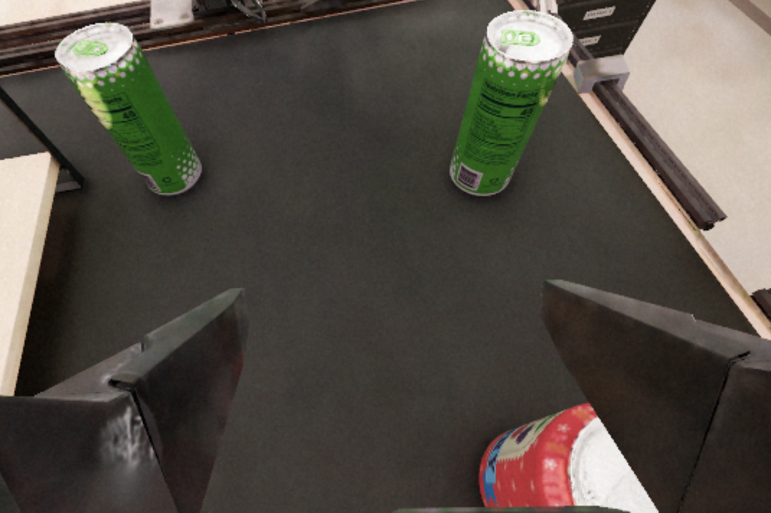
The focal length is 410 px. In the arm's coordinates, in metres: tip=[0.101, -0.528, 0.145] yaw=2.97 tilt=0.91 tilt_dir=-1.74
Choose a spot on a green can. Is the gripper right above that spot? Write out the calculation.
Green can: at (539, 52)
Spot straight below the gripper: (377, 409)
Error right in the image ≈ 0.110 m
Error up in the image ≈ 0.184 m
Image right, in the arm's axes = (cos(yaw), sin(yaw)) = (cos(2.97), sin(2.97)) = (-0.985, 0.171)
Image up, in the arm's axes = (-sin(yaw), cos(yaw)) = (-0.171, -0.985)
Move = error right × image right + error up × image up = 0.110 × (-0.985, 0.171) + 0.184 × (-0.171, -0.985) = (-0.140, -0.162) m
New position = tip + move = (0.101, -0.528) + (-0.140, -0.162) = (-0.039, -0.690) m
Distance to move = √((-0.140)² + (-0.162)²) = 0.214 m
Lined up (within 0.02 m)? 0.214 ≥ 0.02, so no
